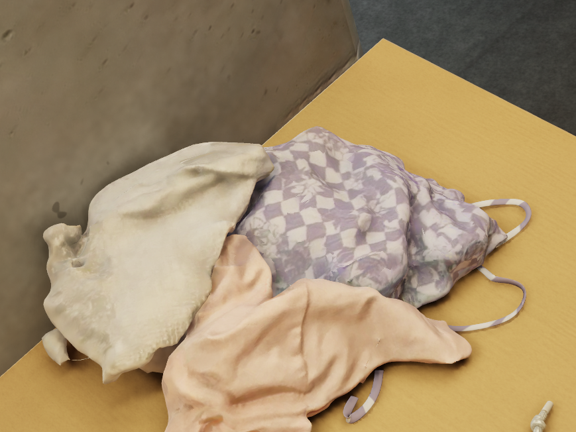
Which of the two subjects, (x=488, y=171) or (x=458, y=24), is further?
(x=458, y=24)

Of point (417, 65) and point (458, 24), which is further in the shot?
point (458, 24)

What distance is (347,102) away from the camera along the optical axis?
4.348 feet

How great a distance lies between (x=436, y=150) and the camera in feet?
4.14

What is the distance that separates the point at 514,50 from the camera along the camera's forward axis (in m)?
2.36

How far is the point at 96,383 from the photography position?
118.6 cm

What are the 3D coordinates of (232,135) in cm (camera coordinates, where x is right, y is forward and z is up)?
(-4.9, 129.2, 7.1)

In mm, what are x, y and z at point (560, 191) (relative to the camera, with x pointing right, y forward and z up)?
(224, 1201, 20)

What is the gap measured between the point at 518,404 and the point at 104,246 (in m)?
0.34

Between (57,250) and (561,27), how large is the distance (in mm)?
1404

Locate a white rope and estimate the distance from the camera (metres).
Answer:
[539,426], 1.052 metres

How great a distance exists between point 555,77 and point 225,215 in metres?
1.28

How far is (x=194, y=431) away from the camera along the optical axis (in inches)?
42.96

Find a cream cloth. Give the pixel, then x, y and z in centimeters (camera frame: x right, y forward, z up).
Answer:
(138, 262), at (-11.6, 112.5, -3.6)

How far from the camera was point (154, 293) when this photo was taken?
1101mm

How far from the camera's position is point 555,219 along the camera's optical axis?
3.881 feet

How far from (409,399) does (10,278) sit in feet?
1.10

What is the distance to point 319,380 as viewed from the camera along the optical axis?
1.09 m

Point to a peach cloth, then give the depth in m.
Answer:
(285,371), 1.076 m

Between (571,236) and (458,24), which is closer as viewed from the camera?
(571,236)
